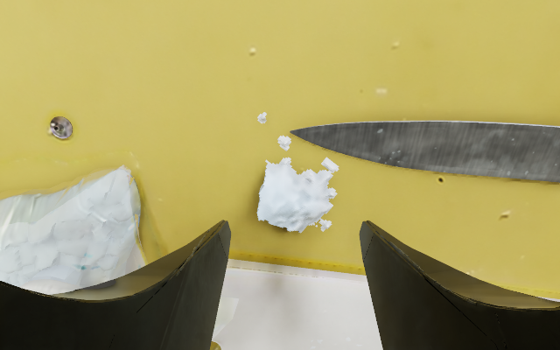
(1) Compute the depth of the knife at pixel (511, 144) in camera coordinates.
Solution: roughly 16.7cm
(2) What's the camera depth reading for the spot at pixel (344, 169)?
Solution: roughly 17.9cm
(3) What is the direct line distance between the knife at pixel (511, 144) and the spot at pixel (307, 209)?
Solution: roughly 11.4cm
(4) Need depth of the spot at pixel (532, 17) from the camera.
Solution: roughly 15.4cm
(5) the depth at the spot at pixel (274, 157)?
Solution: roughly 17.9cm
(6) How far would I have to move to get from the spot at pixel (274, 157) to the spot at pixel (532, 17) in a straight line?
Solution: roughly 14.6cm
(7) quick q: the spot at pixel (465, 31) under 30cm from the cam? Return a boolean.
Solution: true
